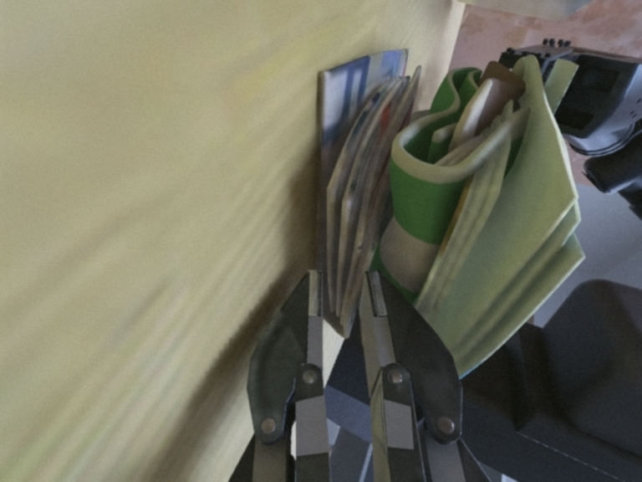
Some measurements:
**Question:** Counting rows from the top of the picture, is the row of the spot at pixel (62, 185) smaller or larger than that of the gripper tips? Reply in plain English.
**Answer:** The row number is smaller for the spot at pixel (62, 185).

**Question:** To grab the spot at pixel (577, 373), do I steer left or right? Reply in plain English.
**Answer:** Going by the photo, right.

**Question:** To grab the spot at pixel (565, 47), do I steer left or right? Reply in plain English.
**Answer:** Going by the photo, right.

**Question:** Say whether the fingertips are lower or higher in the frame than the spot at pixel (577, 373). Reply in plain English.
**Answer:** The fingertips are higher in the frame.

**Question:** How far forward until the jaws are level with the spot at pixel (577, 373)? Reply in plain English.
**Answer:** Roughly 3.0 in.

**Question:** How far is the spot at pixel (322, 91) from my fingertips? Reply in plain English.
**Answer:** approx 3.1 in

